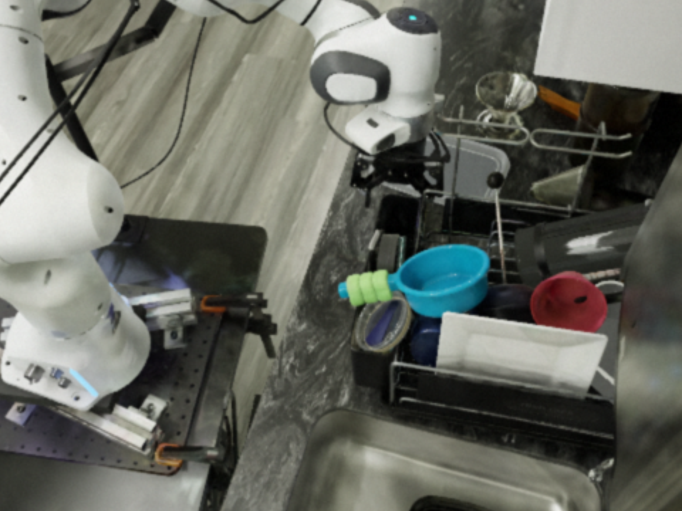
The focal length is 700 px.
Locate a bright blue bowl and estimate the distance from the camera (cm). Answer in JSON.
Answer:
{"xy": [455, 288], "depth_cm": 82.1}

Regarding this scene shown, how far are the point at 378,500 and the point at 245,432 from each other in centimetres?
89.8

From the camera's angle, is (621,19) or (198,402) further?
(198,402)

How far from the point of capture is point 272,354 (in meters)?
1.318

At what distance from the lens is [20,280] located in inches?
31.56

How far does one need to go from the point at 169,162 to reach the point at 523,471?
1.834 m

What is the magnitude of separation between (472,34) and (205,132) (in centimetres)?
134.9

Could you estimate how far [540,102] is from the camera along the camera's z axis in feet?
4.420

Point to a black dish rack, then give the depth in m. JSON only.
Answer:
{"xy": [571, 420], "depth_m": 0.890}

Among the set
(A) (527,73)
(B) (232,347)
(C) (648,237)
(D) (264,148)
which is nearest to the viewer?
(C) (648,237)

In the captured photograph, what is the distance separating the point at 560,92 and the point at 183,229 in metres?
0.765

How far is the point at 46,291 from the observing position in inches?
32.27

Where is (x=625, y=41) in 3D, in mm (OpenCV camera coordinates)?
(269, -202, 666)

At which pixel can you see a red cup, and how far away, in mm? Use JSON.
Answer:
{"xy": [573, 317], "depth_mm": 860}

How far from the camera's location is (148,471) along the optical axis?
39.33 inches

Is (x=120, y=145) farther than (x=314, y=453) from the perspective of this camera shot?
Yes

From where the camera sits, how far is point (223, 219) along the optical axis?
2333 mm

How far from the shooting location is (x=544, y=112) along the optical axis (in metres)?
1.331

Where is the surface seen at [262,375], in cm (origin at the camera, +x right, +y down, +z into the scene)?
(-22.7, 34.4, 199.9)

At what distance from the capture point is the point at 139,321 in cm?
104.3
